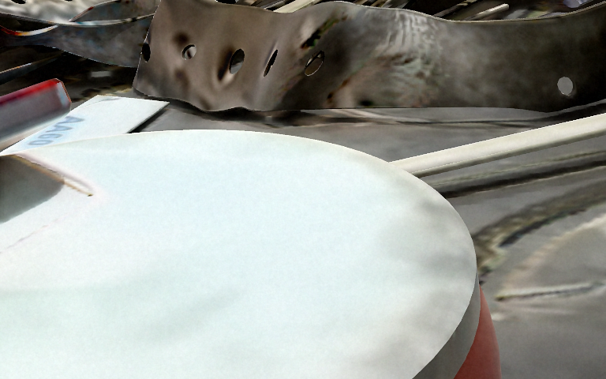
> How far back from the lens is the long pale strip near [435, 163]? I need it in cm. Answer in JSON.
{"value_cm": 47.8}
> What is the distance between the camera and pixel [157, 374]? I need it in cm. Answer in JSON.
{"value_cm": 27.0}
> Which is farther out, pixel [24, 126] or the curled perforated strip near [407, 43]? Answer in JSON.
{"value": "curled perforated strip near [407, 43]"}
